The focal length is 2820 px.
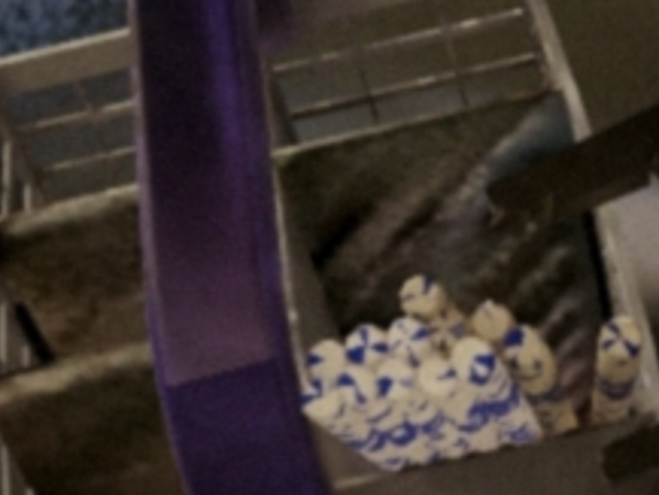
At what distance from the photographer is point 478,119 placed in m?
0.608

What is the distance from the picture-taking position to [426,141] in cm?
61.2

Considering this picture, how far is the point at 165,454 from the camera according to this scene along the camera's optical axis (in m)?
0.603

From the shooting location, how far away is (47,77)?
66.7cm

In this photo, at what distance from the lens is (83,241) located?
0.628m

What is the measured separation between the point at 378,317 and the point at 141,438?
74mm

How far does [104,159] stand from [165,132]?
20.7cm

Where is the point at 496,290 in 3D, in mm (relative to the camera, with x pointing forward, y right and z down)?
(643, 38, 10)

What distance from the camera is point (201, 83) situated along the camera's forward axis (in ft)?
1.594

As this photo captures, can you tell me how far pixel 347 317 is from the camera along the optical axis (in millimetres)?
647

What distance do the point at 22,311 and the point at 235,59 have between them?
166 millimetres

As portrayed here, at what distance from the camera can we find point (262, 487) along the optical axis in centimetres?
45.8

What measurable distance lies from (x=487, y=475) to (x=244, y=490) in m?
0.092

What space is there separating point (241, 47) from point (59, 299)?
0.162 metres

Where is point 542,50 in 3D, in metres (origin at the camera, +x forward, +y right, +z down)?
(0.662, 0.050, -0.046)

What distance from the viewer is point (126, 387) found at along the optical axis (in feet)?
1.930

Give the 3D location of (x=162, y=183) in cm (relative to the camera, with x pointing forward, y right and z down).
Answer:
(47.3, -2.8, -1.1)

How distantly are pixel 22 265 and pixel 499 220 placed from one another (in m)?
0.200
